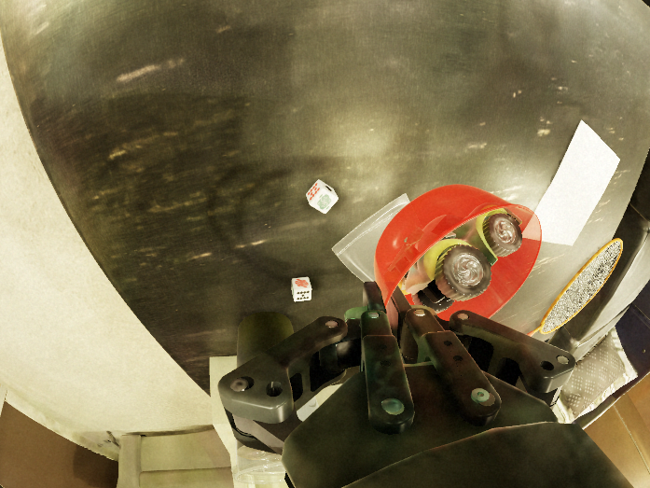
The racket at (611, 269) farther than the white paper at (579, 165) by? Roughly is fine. 0.25 metres
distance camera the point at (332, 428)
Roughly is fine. 0.07 metres
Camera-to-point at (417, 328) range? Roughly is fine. 0.11 metres
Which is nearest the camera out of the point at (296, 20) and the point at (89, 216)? The point at (296, 20)
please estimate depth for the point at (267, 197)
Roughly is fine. 0.22 metres
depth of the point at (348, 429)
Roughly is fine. 0.07 metres
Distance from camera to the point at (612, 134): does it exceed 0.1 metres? Yes
